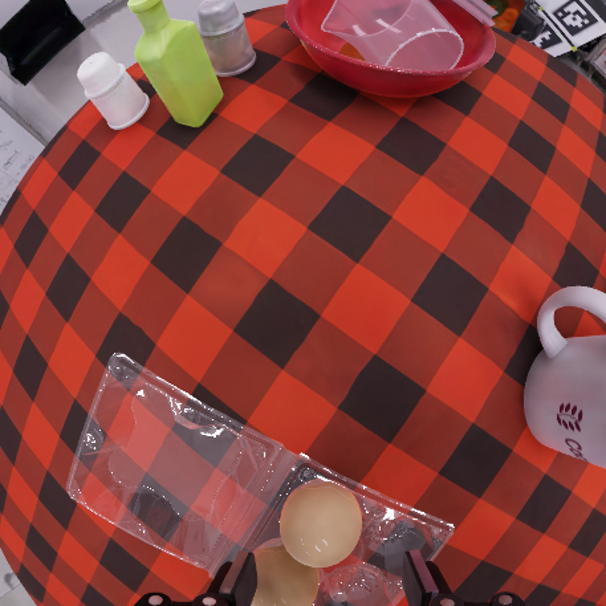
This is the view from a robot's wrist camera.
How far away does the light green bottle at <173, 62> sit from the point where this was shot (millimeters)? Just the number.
168
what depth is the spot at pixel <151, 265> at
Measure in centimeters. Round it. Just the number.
22
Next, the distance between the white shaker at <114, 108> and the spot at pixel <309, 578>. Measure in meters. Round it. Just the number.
0.36
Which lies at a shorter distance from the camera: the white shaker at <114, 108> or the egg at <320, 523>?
egg
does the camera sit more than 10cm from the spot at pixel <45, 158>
Yep
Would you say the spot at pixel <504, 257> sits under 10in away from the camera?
Yep
